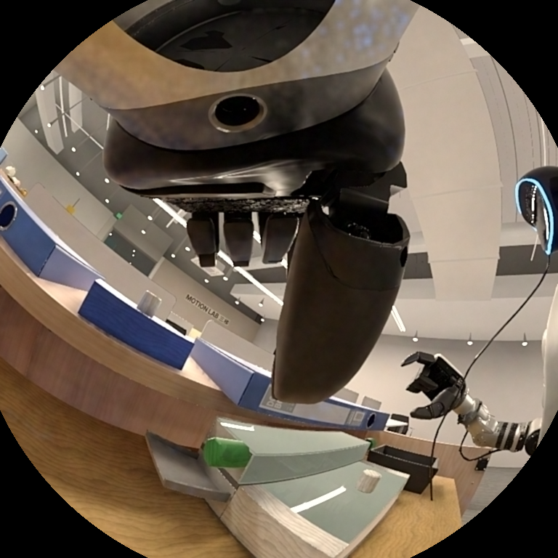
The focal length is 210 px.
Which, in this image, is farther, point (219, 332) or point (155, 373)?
point (219, 332)

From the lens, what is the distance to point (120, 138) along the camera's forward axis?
0.024 meters

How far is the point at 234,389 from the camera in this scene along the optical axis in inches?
6.86

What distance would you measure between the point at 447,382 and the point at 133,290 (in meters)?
1.332

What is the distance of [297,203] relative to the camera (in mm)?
91

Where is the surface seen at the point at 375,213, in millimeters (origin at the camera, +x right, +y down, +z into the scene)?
(26, -17, 51)

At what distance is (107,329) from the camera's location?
13.1cm

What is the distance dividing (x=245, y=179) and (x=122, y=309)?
0.549ft

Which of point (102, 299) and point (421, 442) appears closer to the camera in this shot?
point (102, 299)

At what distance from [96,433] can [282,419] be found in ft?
0.757

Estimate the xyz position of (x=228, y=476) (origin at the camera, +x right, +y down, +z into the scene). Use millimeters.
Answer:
(-41, 162, 117)

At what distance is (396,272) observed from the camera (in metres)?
0.038

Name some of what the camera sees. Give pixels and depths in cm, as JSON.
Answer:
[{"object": "translucent green cover", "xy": [249, 458], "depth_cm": 11.3}, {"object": "blue folder", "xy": [237, 383], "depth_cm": 17.6}]

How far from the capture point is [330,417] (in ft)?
0.697

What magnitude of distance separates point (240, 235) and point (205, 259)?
3.6 cm

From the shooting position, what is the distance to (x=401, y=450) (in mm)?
328

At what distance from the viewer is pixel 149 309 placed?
0.166 m

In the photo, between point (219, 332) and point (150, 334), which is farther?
point (219, 332)
